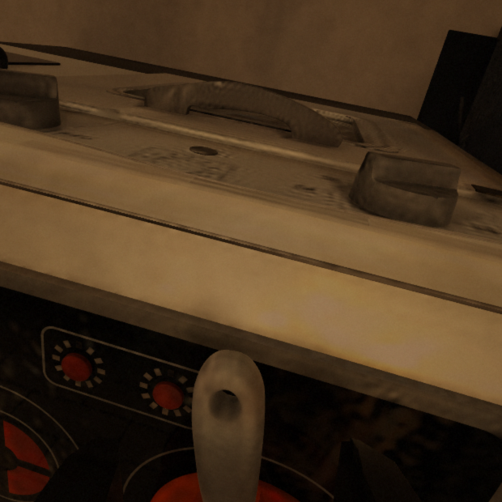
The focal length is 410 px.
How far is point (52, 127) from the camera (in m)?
0.196
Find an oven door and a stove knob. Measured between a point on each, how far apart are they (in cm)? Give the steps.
Oven door: pixel (206, 106), depth ~ 26.2 cm
Stove knob: pixel (419, 201), depth ~ 15.4 cm
Difference across the image ~ 11.1 cm
Depth difference = 26.2 - 15.4 = 10.8 cm
Distance = sqrt(difference across the image**2 + depth difference**2) = sqrt(11.1**2 + 10.8**2) = 15.5 cm
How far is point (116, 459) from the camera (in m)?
0.096
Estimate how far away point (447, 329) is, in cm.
12.4
